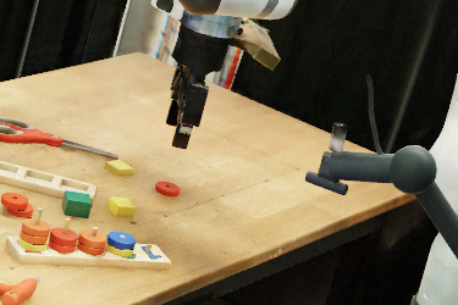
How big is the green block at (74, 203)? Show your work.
True size ≈ 4.0 cm
Edge pixels: (62, 202), (91, 206)
Size in the image = sqrt((91 - 62)^2 + (206 - 202)^2) = 29 px
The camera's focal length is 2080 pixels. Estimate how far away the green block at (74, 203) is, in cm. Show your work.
Distance = focal length * true size / size in the image = 2080 * 4.0 / 29 = 286.9 cm
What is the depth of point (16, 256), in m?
2.618
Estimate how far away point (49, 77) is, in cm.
334.8
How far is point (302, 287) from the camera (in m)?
3.672
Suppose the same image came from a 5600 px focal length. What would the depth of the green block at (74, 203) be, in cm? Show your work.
Distance = focal length * true size / size in the image = 5600 * 4.0 / 29 = 772.4 cm
